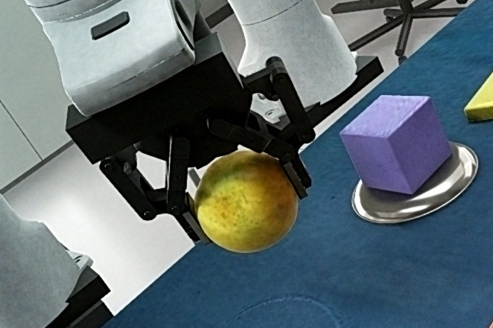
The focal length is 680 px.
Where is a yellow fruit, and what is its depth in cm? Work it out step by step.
Position in the image: (233, 215)
Edges: (200, 224), (289, 180)
Size in pixels = sqrt((289 - 200)**2 + (224 - 180)**2) = 99 px
True size ~ 7.0 cm
Depth = focal length * true size / size in pixels = 680 * 7.0 / 99 = 48.1 cm
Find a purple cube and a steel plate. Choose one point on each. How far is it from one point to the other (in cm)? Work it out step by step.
Purple cube: pixel (410, 132), depth ~ 66.6 cm
Steel plate: pixel (453, 174), depth ~ 67.8 cm
Gap across the image ~ 6.2 cm
Depth gap = 67.8 - 66.6 = 1.2 cm
Straight-line distance = sqrt(gap across the image**2 + depth gap**2) = sqrt(6.2**2 + 1.2**2) = 6.3 cm
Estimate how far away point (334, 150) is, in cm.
86.8
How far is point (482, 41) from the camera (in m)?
0.951
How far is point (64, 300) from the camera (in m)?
0.792
